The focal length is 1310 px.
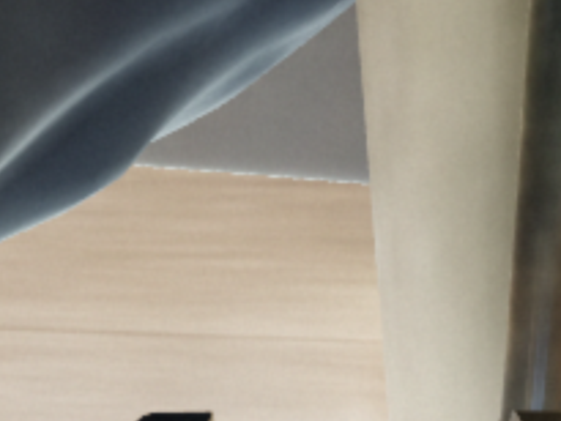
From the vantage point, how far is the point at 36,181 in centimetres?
20.2

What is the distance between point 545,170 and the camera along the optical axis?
12.1cm

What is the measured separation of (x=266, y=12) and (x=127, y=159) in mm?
44

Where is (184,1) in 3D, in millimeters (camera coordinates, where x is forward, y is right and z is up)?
(205, -15, 33)

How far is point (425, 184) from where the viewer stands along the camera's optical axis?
0.450 feet

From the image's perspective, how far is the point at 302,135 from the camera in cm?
46.9

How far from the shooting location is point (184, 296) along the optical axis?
1067mm

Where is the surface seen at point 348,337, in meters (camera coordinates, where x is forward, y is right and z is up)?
(1.047, 0.054, -0.100)

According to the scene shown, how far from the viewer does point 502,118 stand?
13.0 cm

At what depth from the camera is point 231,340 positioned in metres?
1.075

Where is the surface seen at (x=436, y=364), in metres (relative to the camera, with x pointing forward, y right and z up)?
(0.146, 0.017, -0.017)

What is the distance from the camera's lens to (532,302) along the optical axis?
0.128 m

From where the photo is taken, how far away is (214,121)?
47.5 cm
